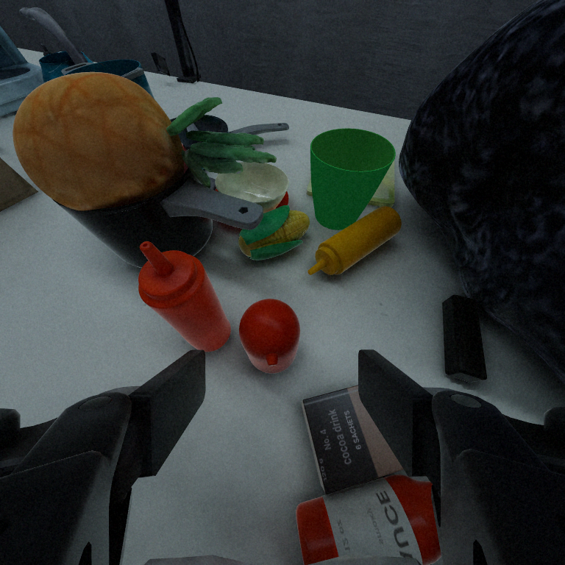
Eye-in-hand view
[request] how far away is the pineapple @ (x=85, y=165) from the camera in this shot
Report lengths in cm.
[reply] 12.6 centimetres from the camera.
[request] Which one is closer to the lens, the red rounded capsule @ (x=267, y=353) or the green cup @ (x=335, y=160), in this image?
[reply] Pretty sure it's the red rounded capsule.
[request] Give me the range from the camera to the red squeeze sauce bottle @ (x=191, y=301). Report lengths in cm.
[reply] Depth: 11.0 centimetres.
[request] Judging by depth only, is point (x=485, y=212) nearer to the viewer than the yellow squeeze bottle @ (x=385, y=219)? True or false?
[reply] True
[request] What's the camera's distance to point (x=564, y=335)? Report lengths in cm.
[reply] I'd say 12.5 centimetres.
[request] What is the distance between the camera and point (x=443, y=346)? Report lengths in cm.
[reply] 17.7 centimetres from the camera.
